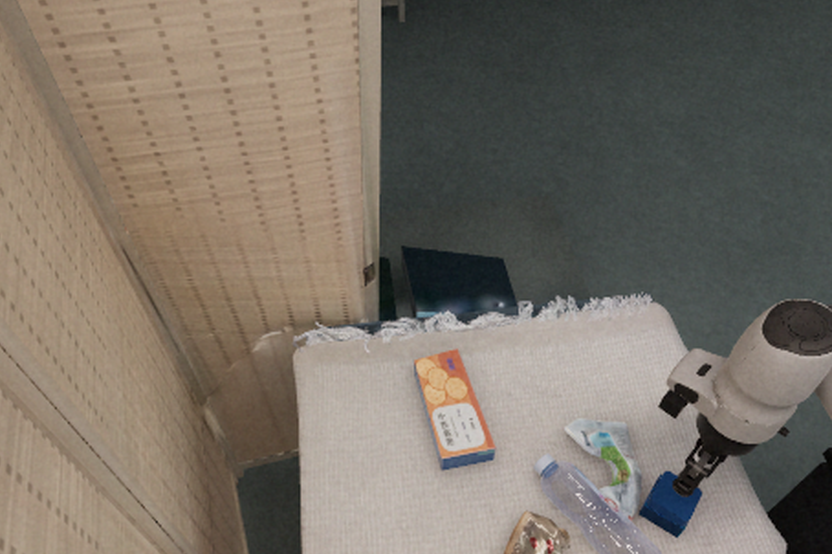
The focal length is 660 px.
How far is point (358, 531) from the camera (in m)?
1.035
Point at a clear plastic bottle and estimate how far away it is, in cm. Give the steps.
Pixel: (627, 540)
Edges: (582, 533), (610, 506)
Span in pixels = √((610 - 582)² + (533 - 506)²) = 39 px
Real span ≈ 5.8 cm
Depth = focal length × real span / span in pixels = 660 × 5.8 / 39 = 98.2 cm
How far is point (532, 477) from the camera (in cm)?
108.3
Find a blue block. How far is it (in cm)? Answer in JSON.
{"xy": [658, 503], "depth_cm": 98.8}
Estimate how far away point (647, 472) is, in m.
1.082
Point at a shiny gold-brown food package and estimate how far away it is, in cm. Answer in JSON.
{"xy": [530, 543], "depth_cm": 95.8}
